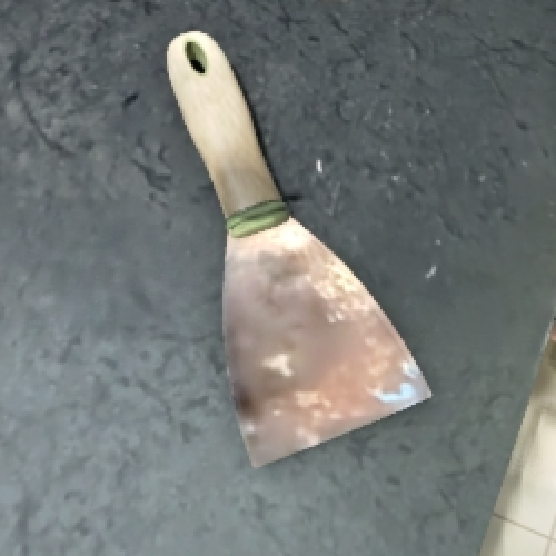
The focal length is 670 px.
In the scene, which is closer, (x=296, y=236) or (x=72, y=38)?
(x=296, y=236)

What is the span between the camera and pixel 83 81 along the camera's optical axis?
324mm

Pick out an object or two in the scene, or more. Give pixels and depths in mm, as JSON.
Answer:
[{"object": "rusty metal scraper", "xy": [292, 303], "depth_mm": 276}]

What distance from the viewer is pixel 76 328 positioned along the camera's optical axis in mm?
284

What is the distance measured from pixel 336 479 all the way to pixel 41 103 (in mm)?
218

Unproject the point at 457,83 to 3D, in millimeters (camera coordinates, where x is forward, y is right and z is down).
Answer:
(320, 85, -92)

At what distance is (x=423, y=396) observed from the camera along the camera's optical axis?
0.871ft

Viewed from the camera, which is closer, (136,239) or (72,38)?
(136,239)

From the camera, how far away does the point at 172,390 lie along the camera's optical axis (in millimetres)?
274

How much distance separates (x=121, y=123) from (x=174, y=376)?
123mm

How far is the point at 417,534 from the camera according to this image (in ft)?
0.834

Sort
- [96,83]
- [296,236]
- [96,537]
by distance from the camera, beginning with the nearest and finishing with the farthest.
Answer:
[96,537], [296,236], [96,83]

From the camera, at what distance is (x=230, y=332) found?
0.893ft

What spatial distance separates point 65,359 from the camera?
11.01 inches

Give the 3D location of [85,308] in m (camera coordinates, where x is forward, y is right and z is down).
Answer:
(0.287, -0.082, 0.013)

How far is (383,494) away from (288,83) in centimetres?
19.1

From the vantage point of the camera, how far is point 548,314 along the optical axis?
0.282m

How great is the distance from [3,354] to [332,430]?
0.140m
